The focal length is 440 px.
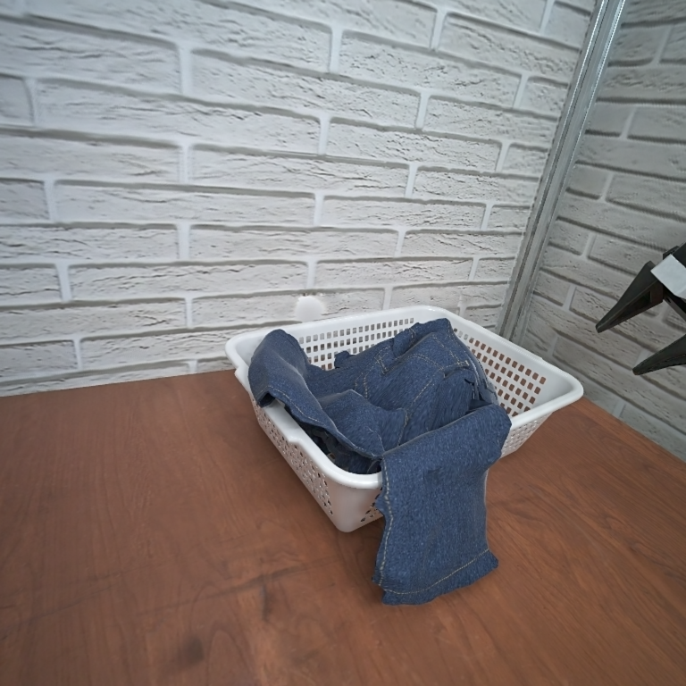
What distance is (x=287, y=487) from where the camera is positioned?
459 millimetres

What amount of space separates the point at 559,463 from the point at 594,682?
0.849ft

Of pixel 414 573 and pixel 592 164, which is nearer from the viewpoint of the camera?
pixel 414 573

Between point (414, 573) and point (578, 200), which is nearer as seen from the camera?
point (414, 573)

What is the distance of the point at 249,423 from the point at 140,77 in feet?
1.293

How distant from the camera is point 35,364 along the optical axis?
53.8 centimetres

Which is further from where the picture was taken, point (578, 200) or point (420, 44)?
point (578, 200)

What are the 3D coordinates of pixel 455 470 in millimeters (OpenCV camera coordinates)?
(93, 105, 367)

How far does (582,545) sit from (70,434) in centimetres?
54.9

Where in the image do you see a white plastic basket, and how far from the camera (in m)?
[352, 508], 0.379 m

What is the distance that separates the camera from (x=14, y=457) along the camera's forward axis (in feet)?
1.471

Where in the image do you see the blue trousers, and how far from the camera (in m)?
(433,447), 0.360 m

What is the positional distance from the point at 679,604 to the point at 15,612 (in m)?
0.542

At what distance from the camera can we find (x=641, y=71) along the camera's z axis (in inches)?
25.02

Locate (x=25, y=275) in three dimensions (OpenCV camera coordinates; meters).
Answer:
(-0.354, -0.075, 0.495)

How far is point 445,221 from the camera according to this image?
2.359 ft

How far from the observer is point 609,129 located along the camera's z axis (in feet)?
2.245

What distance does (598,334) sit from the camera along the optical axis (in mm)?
731

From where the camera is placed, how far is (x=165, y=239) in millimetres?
543
